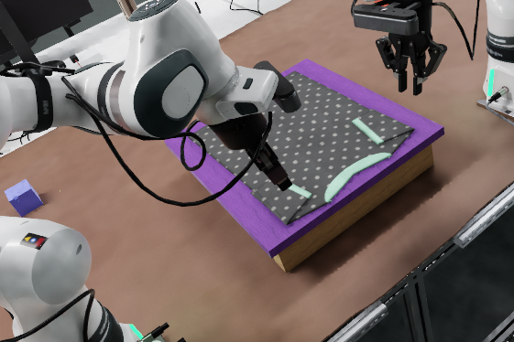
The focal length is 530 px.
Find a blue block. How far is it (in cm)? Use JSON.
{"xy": [23, 198], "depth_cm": 133.9}
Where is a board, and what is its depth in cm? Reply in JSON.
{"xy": [410, 165], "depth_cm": 109.7}
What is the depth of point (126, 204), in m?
1.293
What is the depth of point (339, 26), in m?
1.751
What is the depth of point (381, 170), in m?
1.020
